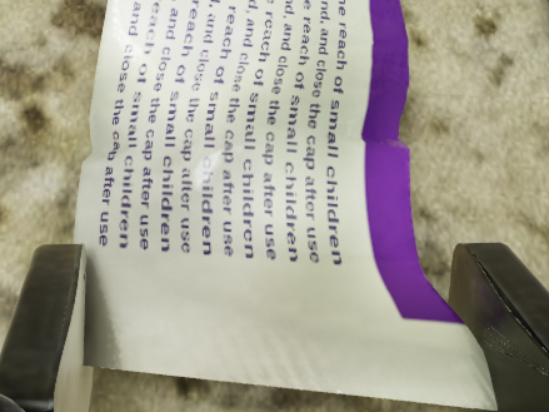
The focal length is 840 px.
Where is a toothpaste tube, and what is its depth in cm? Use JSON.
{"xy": [259, 127], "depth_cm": 12.3}
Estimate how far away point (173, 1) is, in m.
0.133
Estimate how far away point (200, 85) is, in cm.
12.8
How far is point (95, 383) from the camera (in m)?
0.141
